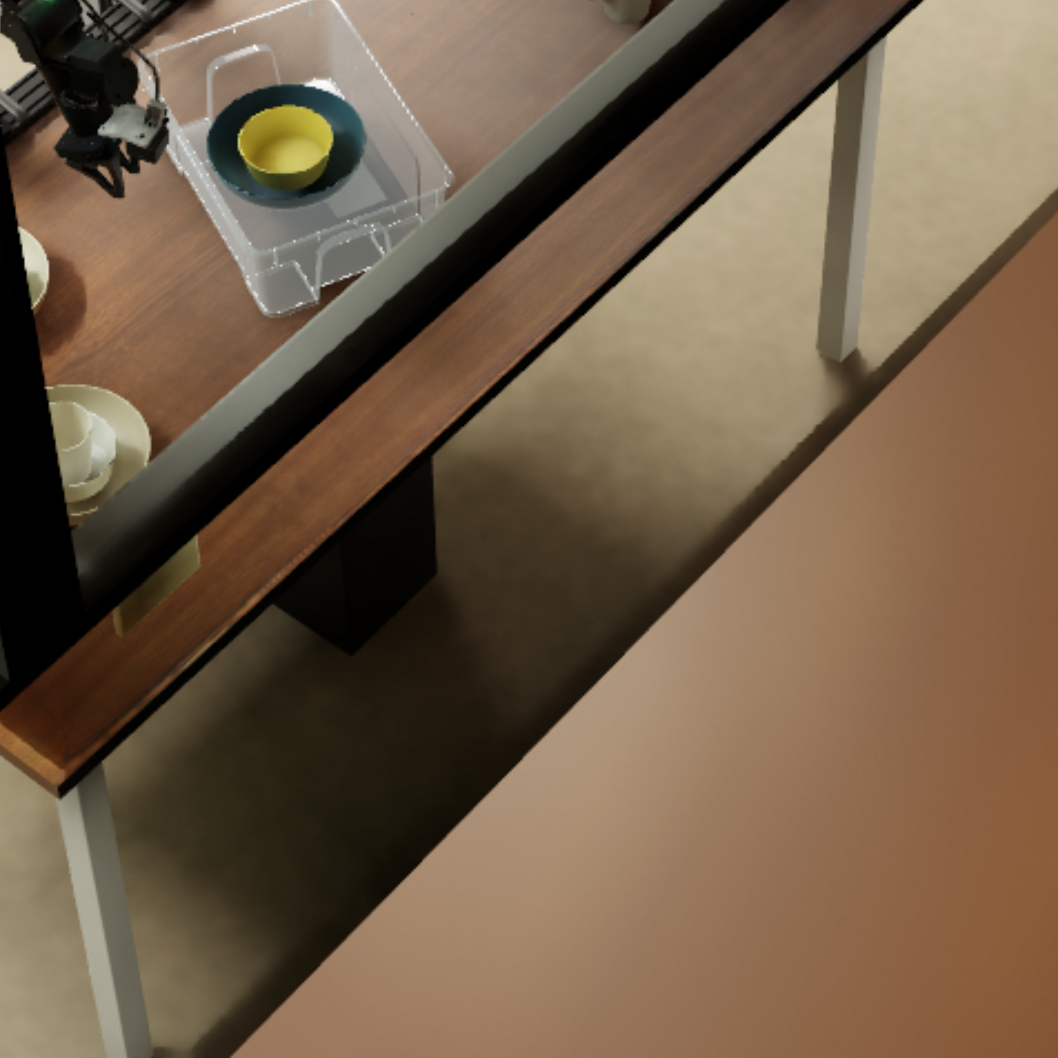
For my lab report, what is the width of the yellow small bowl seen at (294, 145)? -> 11cm
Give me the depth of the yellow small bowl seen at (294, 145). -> 456cm
